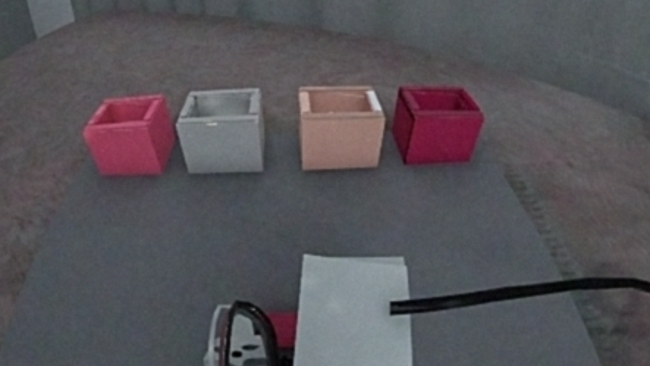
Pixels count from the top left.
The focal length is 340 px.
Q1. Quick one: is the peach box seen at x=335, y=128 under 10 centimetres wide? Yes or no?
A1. yes

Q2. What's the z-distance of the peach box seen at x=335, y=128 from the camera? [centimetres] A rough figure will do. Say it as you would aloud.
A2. twenty-five centimetres

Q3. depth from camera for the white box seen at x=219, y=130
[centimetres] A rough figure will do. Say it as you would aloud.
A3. twenty-five centimetres

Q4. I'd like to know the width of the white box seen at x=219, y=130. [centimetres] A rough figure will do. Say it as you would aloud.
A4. seven centimetres

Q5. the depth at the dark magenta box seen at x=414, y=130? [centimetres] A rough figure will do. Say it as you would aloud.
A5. twenty-six centimetres

